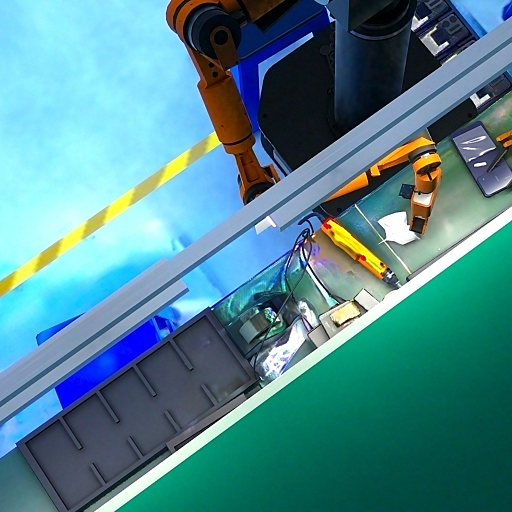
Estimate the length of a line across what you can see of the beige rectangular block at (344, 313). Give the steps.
Real size ≈ 5.8 cm
Edge pixels: (333, 321), (357, 306)
Apparent size = √((357 - 333)² + (321 - 306)²) = 28 px
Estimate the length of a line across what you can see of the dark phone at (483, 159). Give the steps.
Real size ≈ 16.3 cm
Edge pixels: (464, 127), (502, 190)
Apparent size = √((502 - 464)² + (190 - 127)²) = 74 px
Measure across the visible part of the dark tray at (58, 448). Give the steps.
Real size ≈ 48.6 cm
Edge pixels: (40, 482), (234, 344)
Apparent size = √((234 - 40)² + (482 - 344)²) = 238 px
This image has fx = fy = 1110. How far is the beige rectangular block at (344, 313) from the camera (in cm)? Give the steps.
Depth = focal length × real size / apparent size = 1110 × 5.8 / 28 = 229.9 cm
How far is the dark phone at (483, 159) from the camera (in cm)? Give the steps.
Depth = focal length × real size / apparent size = 1110 × 16.3 / 74 = 244.5 cm
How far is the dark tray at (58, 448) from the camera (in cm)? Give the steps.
Depth = focal length × real size / apparent size = 1110 × 48.6 / 238 = 226.7 cm
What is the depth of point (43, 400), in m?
3.05
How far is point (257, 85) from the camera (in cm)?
298.1
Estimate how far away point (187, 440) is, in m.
2.27
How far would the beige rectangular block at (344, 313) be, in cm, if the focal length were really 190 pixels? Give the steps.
Depth = focal length × real size / apparent size = 190 × 5.8 / 28 = 39.4 cm
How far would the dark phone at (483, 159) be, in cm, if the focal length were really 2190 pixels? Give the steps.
Depth = focal length × real size / apparent size = 2190 × 16.3 / 74 = 482.4 cm
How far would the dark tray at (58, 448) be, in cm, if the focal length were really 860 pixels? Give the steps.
Depth = focal length × real size / apparent size = 860 × 48.6 / 238 = 175.6 cm
